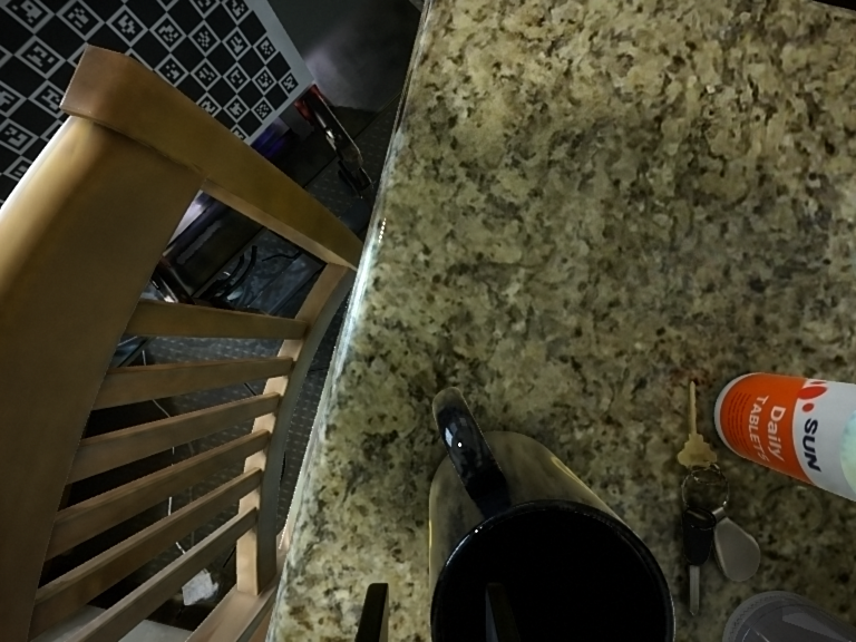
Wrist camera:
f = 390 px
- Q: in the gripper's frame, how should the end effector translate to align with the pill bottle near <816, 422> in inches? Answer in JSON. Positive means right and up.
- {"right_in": 6.5, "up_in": 2.3}
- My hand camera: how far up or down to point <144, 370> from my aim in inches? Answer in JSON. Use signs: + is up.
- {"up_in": 2.8}
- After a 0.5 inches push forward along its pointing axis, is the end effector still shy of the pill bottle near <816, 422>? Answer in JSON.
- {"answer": true}
